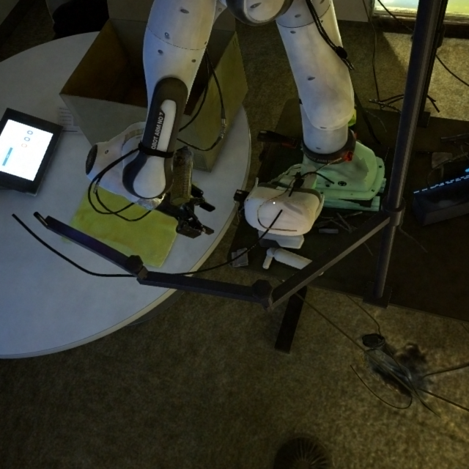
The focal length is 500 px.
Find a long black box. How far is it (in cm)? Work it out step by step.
Position in the image: (457, 202)
Endpoints: (438, 187), (447, 219)
Size in the image = √((447 − 438)² + (219 − 187)²) = 33 px
Actual size ≈ 8.5 cm
Distance = focal length × actual size ÷ size in the image = 500 × 8.5 ÷ 33 = 128.8 cm
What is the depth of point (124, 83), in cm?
183.8
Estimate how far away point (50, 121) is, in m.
1.86
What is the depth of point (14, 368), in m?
2.17
